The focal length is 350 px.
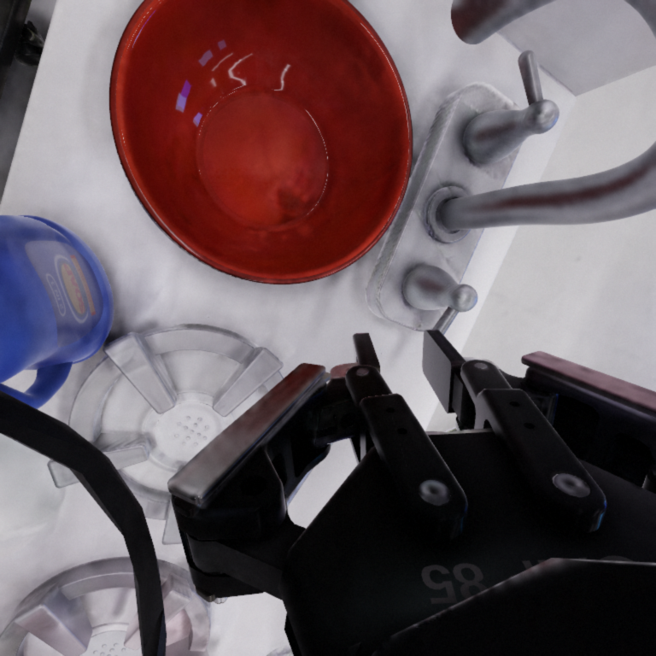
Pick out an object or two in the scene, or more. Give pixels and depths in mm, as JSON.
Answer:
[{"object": "red bowl", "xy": [311, 88], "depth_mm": 228}, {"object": "toy tap spout", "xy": [614, 196], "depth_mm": 126}, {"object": "toy tap knob", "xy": [441, 289], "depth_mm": 203}]

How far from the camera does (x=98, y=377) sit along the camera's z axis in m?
0.198

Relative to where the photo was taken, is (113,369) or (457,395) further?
(113,369)

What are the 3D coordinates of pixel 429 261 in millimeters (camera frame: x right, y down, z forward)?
(67, -44, 234)

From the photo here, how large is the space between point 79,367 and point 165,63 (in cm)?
17.3

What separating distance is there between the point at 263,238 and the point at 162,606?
0.644ft

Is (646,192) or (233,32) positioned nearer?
(646,192)

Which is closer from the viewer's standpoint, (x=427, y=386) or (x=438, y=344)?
(x=438, y=344)

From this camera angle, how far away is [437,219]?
0.226 m

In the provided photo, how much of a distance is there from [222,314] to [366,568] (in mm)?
183

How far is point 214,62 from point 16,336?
185 millimetres

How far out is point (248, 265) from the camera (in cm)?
20.2

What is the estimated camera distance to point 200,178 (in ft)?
0.733

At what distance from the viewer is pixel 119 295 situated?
0.663ft

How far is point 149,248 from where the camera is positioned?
201 mm

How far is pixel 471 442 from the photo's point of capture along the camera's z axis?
3.49 inches

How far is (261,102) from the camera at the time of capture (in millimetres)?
229

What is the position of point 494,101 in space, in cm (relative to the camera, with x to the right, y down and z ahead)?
(10.3, -14.0, 22.0)
